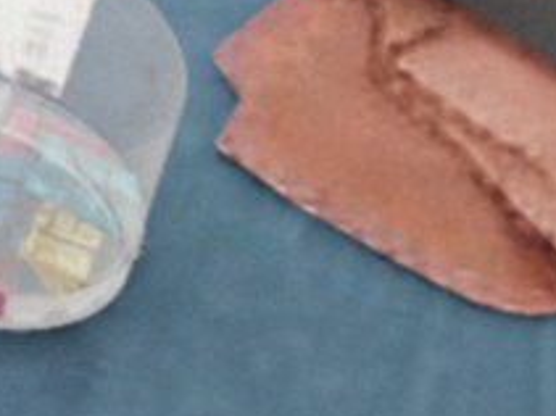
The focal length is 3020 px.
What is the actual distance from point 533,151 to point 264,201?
85 millimetres

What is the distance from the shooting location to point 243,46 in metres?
0.979

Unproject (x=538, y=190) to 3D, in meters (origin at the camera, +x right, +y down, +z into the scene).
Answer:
(0.081, -0.005, 0.937)

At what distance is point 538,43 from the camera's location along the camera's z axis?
0.953m

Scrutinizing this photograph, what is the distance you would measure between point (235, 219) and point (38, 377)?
3.35 inches

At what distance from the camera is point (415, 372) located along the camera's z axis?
90.8 centimetres

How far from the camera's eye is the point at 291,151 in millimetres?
952

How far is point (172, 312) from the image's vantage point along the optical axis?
3.010 feet

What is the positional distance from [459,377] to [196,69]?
5.64 inches

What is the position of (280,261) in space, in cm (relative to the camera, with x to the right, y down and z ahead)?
(0.1, 1.7, 93.1)

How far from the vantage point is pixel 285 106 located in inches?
37.93

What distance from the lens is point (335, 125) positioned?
0.959 meters

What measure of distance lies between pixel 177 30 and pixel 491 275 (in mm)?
139

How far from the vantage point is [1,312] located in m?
0.903
